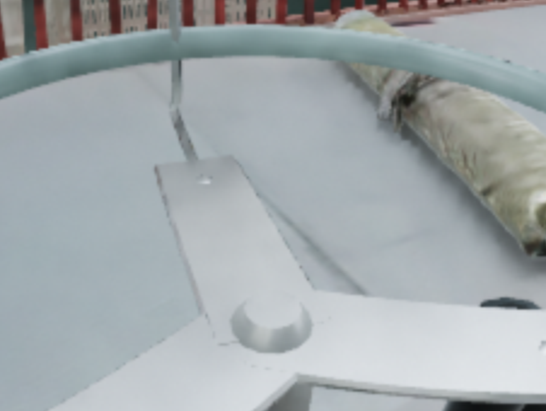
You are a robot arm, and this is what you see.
Depth estimate for pixel 402,184, please. [cm] Roughly 44.7cm.
Depth to pixel 216,44, please. [cm] Roughly 9.1cm.
I want to know how far pixel 78,291 is from the camera. [cm] Roughly 32.6cm.
